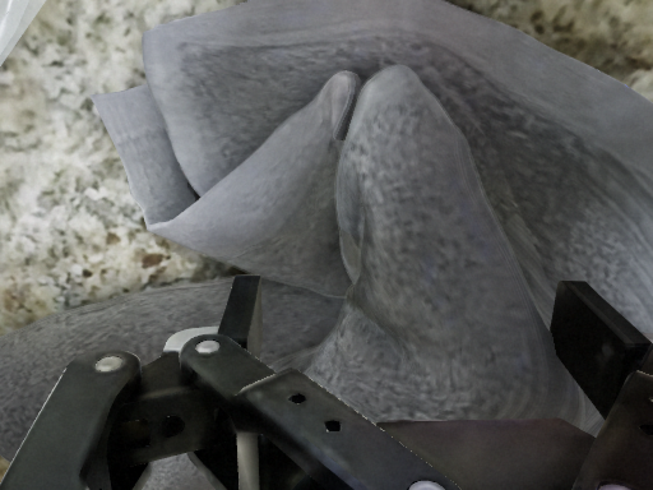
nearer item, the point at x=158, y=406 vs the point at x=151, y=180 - The point at x=158, y=406
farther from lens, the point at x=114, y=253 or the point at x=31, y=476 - The point at x=114, y=253
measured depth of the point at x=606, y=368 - 13 centimeters
